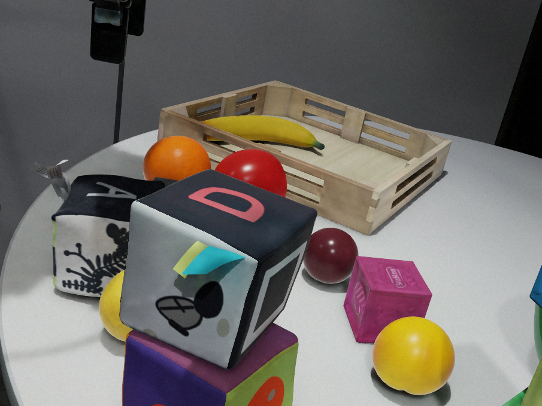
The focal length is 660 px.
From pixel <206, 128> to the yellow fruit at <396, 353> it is 42 cm.
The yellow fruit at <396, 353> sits 47 cm from the camera.
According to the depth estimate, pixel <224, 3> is 148 cm from the camera.
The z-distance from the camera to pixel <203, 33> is 151 cm.
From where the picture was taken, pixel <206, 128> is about 80 cm away.
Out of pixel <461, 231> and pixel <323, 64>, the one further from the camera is pixel <323, 64>.
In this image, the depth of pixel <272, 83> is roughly 103 cm.
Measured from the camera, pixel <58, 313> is 51 cm away.
